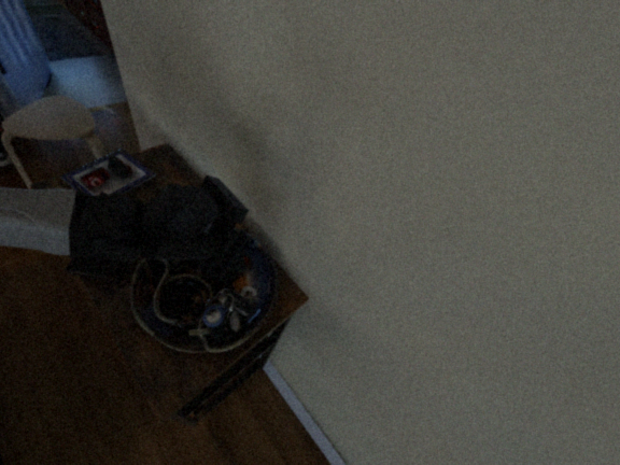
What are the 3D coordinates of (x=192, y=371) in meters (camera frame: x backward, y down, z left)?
(-0.483, 0.250, 0.215)

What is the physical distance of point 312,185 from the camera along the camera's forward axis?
1.474ft

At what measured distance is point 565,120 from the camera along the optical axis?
222 mm

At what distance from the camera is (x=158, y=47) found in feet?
1.97

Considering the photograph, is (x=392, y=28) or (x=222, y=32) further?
(x=222, y=32)

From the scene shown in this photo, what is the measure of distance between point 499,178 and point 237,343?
17.48 inches

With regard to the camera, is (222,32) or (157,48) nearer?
(222,32)

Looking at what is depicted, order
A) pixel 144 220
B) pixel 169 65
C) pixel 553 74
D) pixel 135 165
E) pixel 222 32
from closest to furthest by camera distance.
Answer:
1. pixel 553 74
2. pixel 144 220
3. pixel 222 32
4. pixel 169 65
5. pixel 135 165

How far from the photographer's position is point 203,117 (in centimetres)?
59.9

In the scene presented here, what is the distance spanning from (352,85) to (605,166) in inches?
8.99

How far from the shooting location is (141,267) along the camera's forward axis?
0.52 metres

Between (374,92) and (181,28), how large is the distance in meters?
0.44

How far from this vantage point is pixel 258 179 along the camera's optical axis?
1.817 feet

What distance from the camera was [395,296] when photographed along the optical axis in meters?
0.43

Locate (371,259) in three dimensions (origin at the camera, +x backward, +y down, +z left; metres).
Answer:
(-0.432, 0.042, -0.090)

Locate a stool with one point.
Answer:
(72,114)

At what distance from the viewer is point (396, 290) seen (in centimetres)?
42.5

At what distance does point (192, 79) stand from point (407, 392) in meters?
0.74
